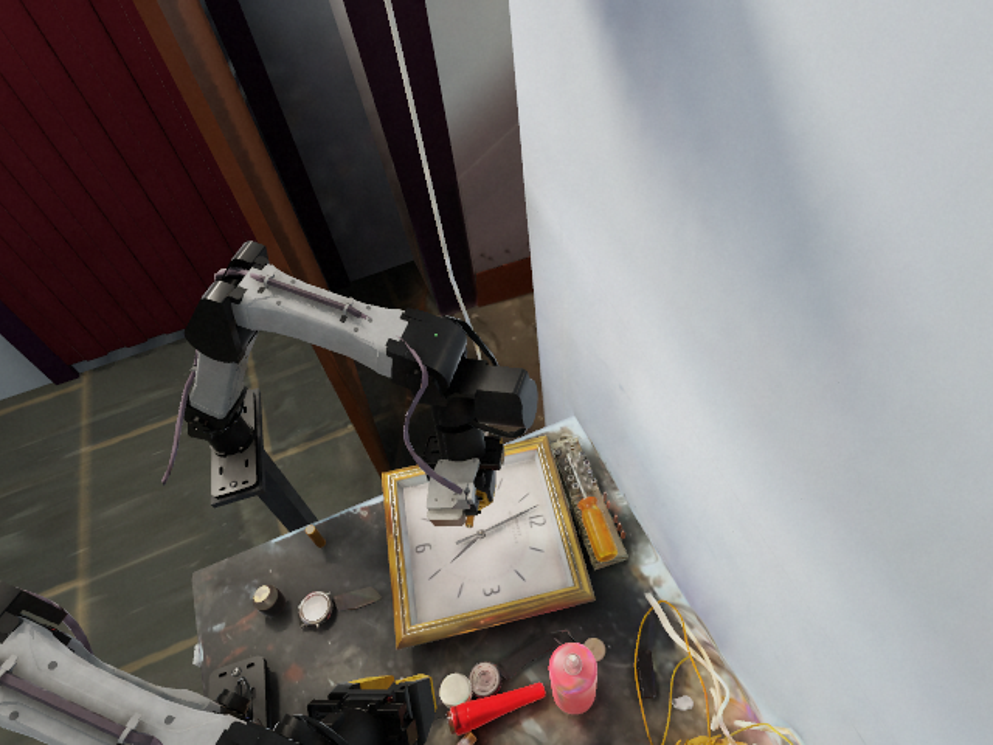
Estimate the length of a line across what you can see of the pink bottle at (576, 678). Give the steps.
Real size: about 5.0 cm
Endpoints: (551, 678), (597, 678)
Apparent size = 597 - 551 = 46 px
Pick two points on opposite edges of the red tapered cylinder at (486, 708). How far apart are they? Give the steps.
Real size: about 12.1 cm
Endpoints: (448, 724), (542, 686)
Apparent size = sqrt((542 - 448)^2 + (724 - 686)^2) = 101 px
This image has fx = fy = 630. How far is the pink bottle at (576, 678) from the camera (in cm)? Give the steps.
Distance = focal length * real size / apparent size = 630 * 5.0 / 46 = 68.5 cm
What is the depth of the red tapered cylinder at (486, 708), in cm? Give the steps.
Distance = focal length * real size / apparent size = 630 * 12.1 / 101 = 75.5 cm
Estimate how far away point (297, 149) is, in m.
1.980
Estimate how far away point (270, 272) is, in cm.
66.2
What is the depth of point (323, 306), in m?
0.664
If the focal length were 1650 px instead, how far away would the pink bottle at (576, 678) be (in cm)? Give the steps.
Distance = focal length * real size / apparent size = 1650 * 5.0 / 46 = 179.3 cm
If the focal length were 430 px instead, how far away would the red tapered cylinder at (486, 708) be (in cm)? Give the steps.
Distance = focal length * real size / apparent size = 430 * 12.1 / 101 = 51.5 cm
